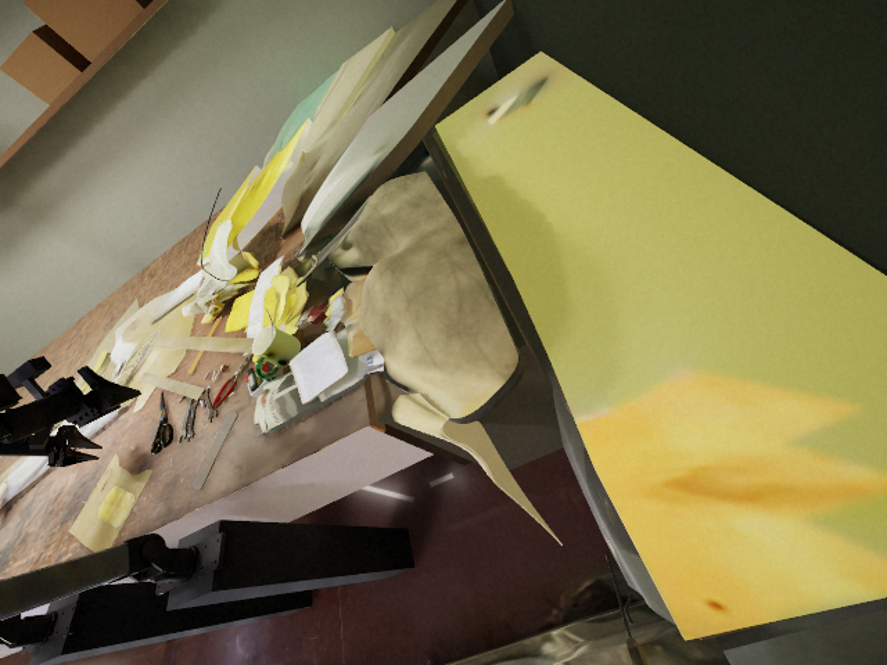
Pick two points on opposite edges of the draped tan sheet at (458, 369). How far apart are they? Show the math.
True size: about 24.0 cm
Edge pixels: (404, 391), (516, 346)
Apparent size = sqrt((516 - 404)^2 + (391 - 346)^2) = 121 px
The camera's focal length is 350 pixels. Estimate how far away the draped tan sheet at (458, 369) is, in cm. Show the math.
Depth = focal length * true size / apparent size = 350 * 24.0 / 121 = 69.4 cm
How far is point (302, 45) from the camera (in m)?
1.70
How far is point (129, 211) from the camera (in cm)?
206.0
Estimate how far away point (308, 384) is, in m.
0.86
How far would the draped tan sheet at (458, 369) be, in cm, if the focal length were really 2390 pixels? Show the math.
Depth = focal length * true size / apparent size = 2390 * 24.0 / 121 = 474.0 cm
